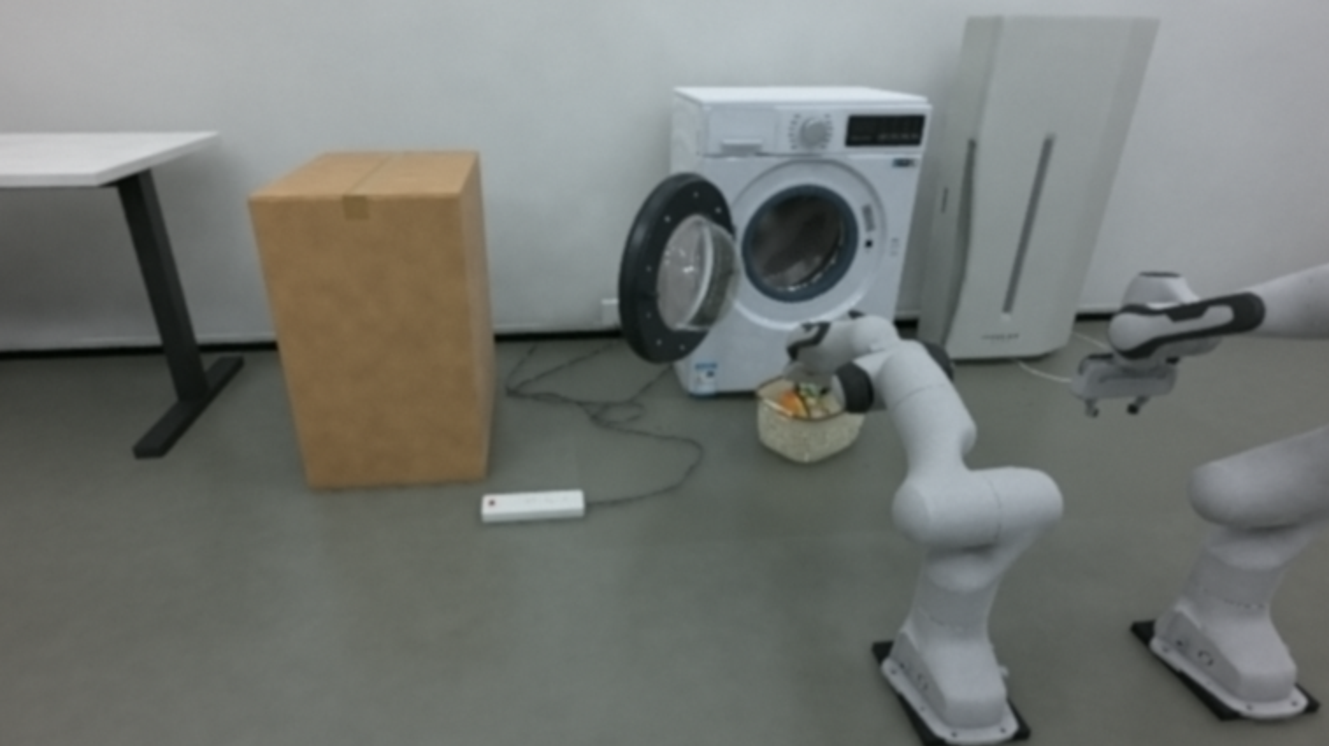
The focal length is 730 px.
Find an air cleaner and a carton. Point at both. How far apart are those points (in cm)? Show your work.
Air cleaner: at (1036, 241), depth: about 226.0 cm
Carton: at (366, 408), depth: about 168.7 cm
Offset across the image: about 194.1 cm
Depth offset = 226.0 - 168.7 = 57.3 cm
Total distance = sqrt(offset across the image^2 + depth offset^2) = sqrt(194.1^2 + 57.3^2) = 202.4 cm
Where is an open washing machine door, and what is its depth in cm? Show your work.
Pixel: (690, 248)
Edges: (681, 172), (681, 359)
Size in the image = 359 - 172 = 187 px
Real size: about 46.2 cm
Depth = focal length * real size / size in the image = 730 * 46.2 / 187 = 180.4 cm
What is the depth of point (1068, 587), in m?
1.468
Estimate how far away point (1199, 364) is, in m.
2.467
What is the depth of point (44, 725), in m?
1.165
